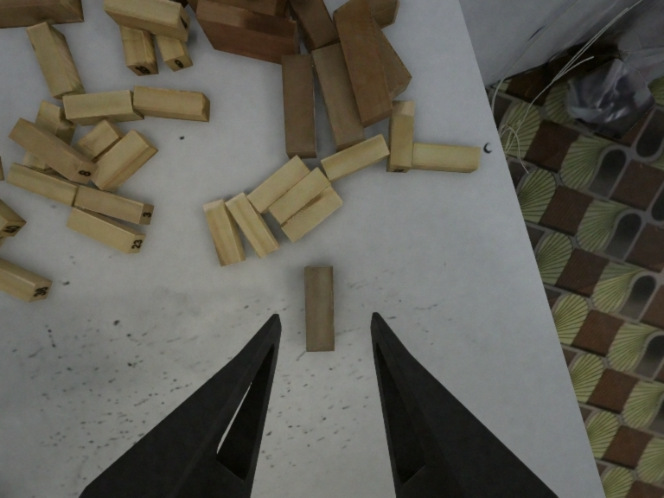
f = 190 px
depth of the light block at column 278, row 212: 5.8 inches
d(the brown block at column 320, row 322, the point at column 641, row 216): 50.0 inches
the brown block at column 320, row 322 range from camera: 5.9 inches
